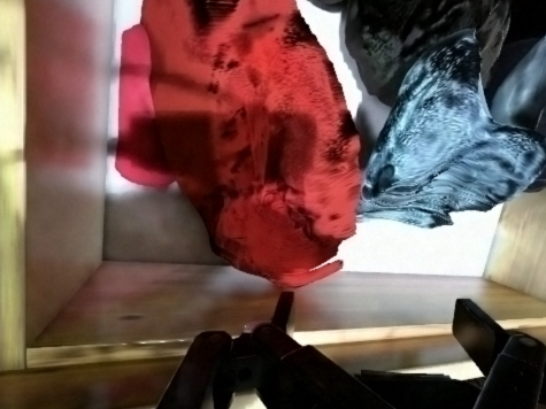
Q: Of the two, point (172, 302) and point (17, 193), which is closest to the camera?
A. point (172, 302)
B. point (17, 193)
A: B
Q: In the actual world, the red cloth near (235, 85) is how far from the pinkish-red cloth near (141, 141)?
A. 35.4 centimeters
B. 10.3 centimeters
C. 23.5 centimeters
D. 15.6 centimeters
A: B
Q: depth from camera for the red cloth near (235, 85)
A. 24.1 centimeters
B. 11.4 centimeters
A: A
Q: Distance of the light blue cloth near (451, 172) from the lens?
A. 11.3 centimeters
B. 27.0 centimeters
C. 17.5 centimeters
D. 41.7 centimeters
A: B
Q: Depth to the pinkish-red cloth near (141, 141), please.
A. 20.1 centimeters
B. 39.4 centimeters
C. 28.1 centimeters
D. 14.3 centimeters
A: C
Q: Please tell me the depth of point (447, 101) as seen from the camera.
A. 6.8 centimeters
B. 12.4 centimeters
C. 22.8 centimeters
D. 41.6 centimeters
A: C
